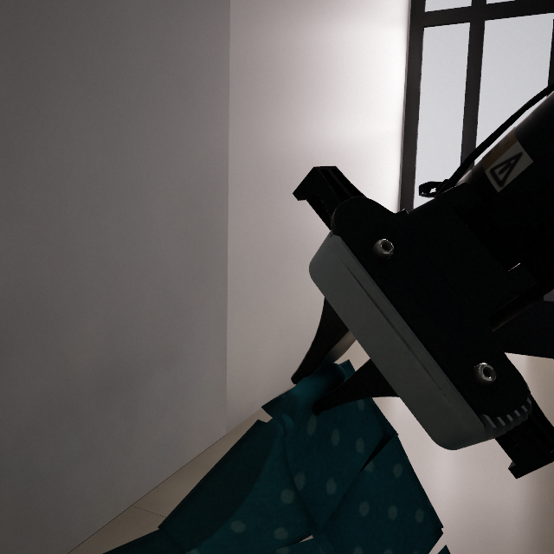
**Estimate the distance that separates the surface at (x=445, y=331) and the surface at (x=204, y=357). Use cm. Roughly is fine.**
Close to 90 cm.

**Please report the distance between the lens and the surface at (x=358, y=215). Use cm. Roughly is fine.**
It's 17 cm away.

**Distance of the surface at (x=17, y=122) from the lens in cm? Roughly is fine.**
About 61 cm from the camera.

